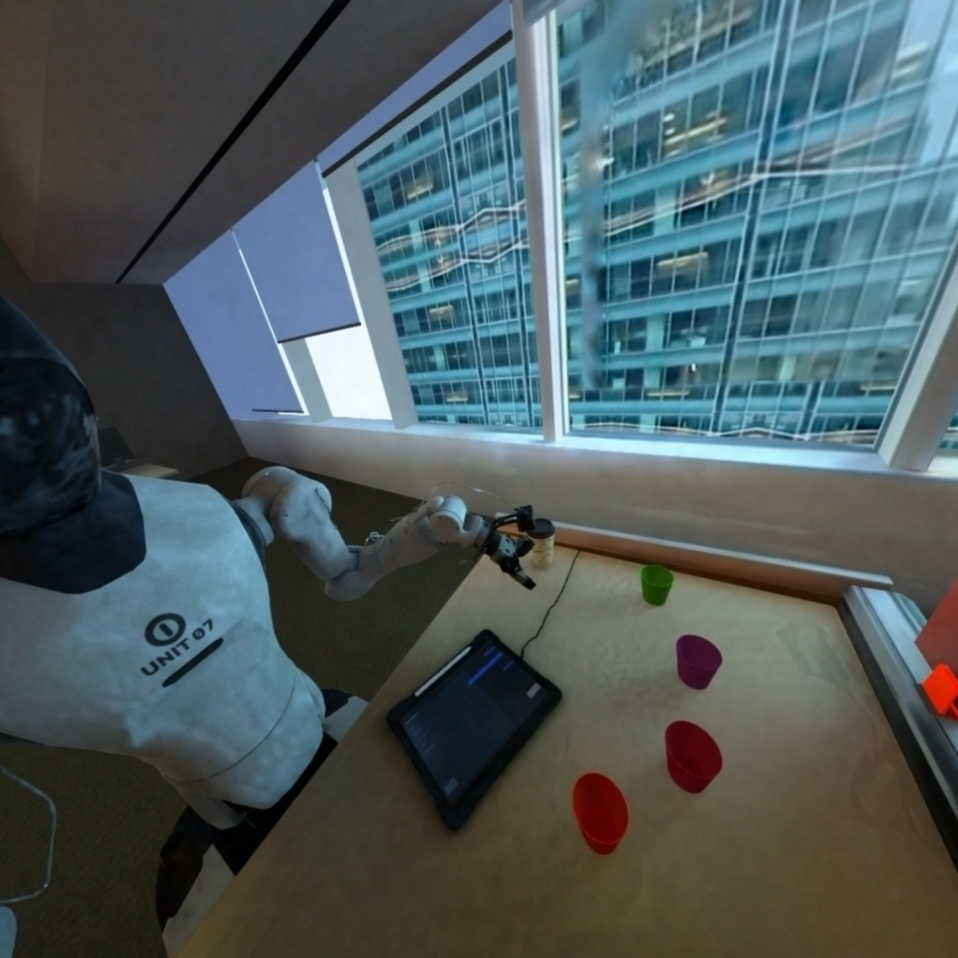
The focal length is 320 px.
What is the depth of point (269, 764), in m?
0.579
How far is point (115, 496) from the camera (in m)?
0.400
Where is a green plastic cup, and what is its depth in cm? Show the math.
Position in the image: (662, 583)
Edges: (657, 565), (657, 606)
Apparent span = 606 - 565 = 41 px
Physical span ~ 10.8 cm
Distance = focal length * physical span / apparent span = 320 * 10.8 / 41 = 84.3 cm
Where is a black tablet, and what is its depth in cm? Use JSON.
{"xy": [461, 744], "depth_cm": 63.9}
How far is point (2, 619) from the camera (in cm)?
31.5
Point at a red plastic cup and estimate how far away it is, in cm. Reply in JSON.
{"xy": [602, 812], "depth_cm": 53.4}
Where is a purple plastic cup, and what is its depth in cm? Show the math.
Position in the image: (691, 648)
Edges: (682, 680), (707, 640)
Apparent span = sqrt((707 - 682)**2 + (680 - 640)**2) = 47 px
Physical span ~ 10.2 cm
Distance = focal length * physical span / apparent span = 320 * 10.2 / 47 = 69.4 cm
